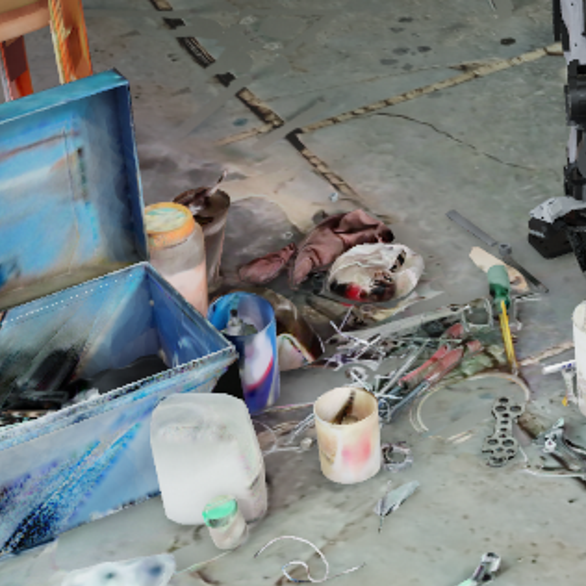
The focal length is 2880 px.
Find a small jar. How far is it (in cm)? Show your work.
Location: (217, 518)
Edges: (214, 497), (236, 546)
Span in pixels = √((236 − 214)² + (546 − 497)²) = 54 px
Real span ≈ 7.3 cm
Distance = focal length × real span ÷ span in pixels = 2880 × 7.3 ÷ 54 = 389.3 cm
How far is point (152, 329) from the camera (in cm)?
418.7
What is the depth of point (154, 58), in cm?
502.1
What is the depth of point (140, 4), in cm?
519.2
